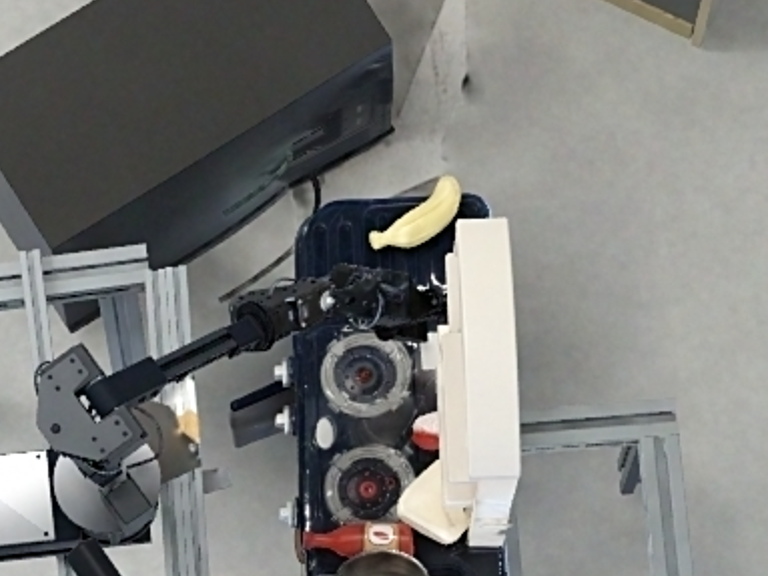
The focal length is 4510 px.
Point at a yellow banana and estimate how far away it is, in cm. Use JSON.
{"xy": [444, 197], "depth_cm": 426.0}
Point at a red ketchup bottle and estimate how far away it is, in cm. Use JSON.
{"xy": [343, 544], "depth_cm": 418.8}
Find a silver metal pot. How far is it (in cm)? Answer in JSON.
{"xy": [400, 568], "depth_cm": 419.5}
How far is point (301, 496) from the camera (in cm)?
423.4
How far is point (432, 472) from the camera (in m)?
4.19
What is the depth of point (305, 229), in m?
4.29
